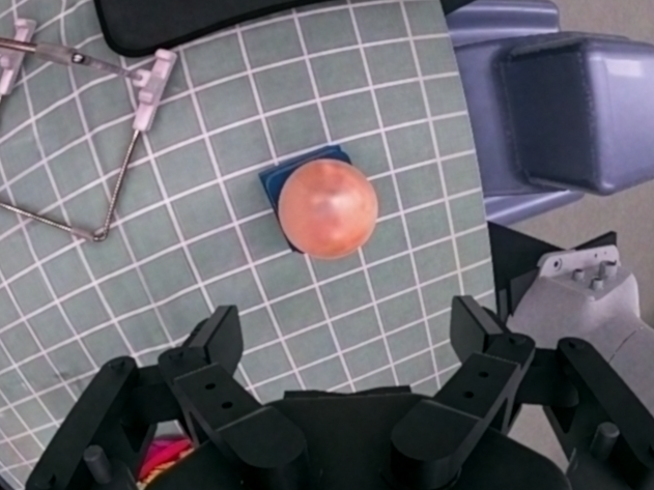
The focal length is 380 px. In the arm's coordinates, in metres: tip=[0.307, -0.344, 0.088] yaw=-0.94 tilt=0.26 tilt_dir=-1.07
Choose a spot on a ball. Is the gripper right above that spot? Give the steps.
Ball: at (319, 213)
Where the gripper would land: (299, 244)
Error right in the picture ≈ 0.005 m
Error up in the picture ≈ 0.031 m
Picture right, in the arm's axes = (cos(yaw), sin(yaw)) = (cos(-0.94), sin(-0.94)) = (0.590, -0.808)
Picture up, in the arm's axes = (-sin(yaw), cos(yaw)) = (0.808, 0.590)
Move = error right · picture right + error up · picture up = 0.005 · (0.590, -0.808) + 0.031 · (0.808, 0.590) = (0.028, 0.014) m
New position = tip + move = (0.307, -0.344) + (0.028, 0.014) = (0.335, -0.330) m
Distance to move = √(0.028² + 0.014²) = 0.031 m
Lined up (within 0.02 m)? 0.031 ≥ 0.02, so no
